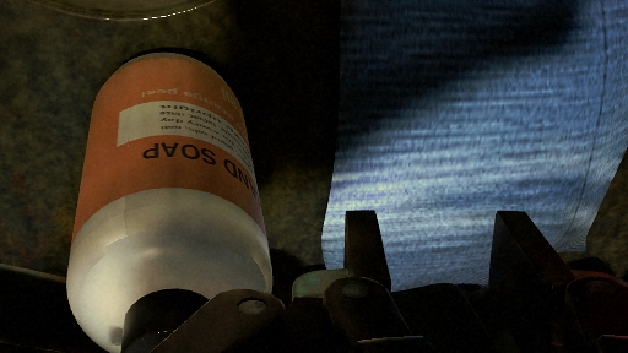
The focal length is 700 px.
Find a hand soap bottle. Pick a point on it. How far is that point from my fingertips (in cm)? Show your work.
Where the fingertips would meet: at (430, 249), depth ~ 17.1 cm
Hand soap bottle: at (194, 221), depth ~ 20.4 cm
Forward = object depth - fingertip depth = 20.4 - 17.1 = 3.3 cm
Right of the fingertips ~ -6.4 cm
Down from the fingertips ~ -0.5 cm
Distance = sqrt(forward**2 + right**2 + down**2) = sqrt(3.3**2 + (-6.4)**2 + (-0.5)**2) = 7.2 cm
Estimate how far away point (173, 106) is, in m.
0.252
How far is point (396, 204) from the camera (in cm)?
35.7
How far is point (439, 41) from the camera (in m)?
0.311
